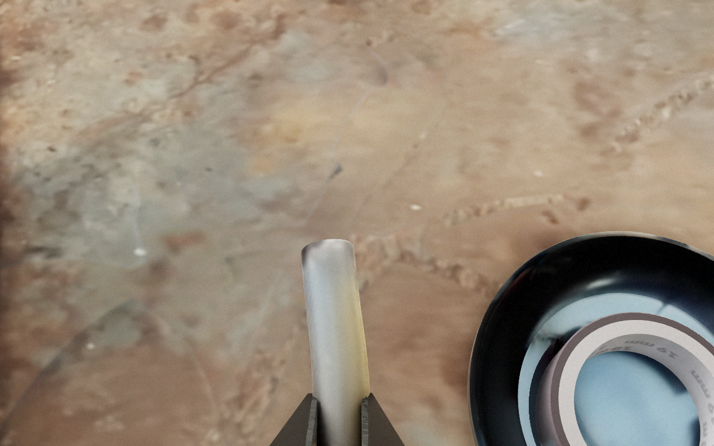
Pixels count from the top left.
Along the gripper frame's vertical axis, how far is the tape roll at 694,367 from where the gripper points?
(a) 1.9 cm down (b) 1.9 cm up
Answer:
a
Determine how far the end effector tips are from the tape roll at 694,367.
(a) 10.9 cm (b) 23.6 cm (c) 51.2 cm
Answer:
a
